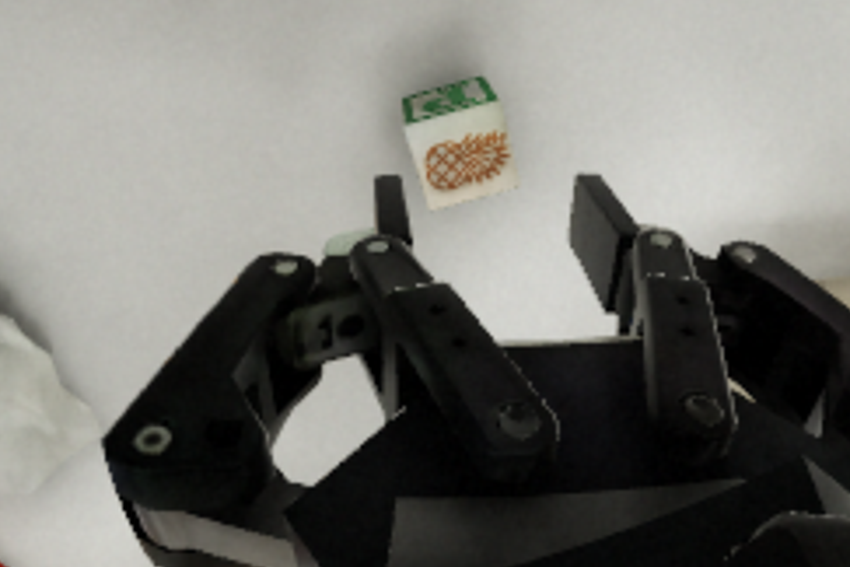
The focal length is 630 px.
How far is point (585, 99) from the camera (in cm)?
20.3
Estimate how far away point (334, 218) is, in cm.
22.8
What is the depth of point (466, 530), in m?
0.07
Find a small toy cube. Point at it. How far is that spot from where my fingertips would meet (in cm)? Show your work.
Where the fingertips would meet: pixel (486, 202), depth ≈ 17.0 cm
Small toy cube: pixel (456, 127), depth ≈ 17.9 cm
Ahead = object depth - fingertip depth = 17.9 - 17.0 = 0.9 cm
Right of the fingertips ≈ -0.7 cm
Down from the fingertips ≈ -2.3 cm
Distance = √(ahead² + right² + down²) = √(0.9² + (-0.7)² + (-2.3)²) = 2.6 cm
